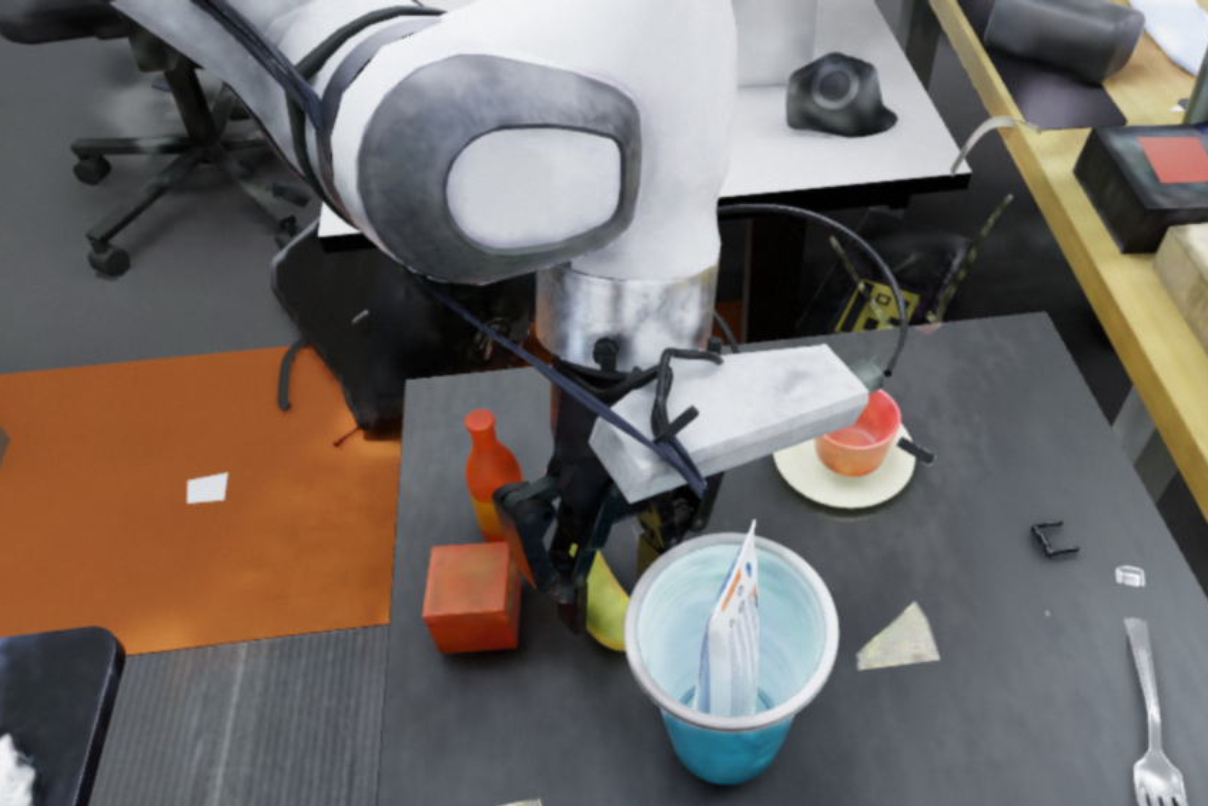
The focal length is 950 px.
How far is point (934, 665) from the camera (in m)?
0.56
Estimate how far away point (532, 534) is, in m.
0.48
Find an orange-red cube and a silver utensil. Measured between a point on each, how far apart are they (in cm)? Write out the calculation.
Orange-red cube: at (489, 608), depth ~ 53.2 cm
Silver utensil: at (1154, 771), depth ~ 51.5 cm
Difference across the image ~ 37.2 cm
Depth difference = 53.2 - 51.5 = 1.7 cm
Distance = sqrt(difference across the image**2 + depth difference**2) = sqrt(37.2**2 + 1.7**2) = 37.2 cm
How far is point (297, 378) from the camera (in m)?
1.73
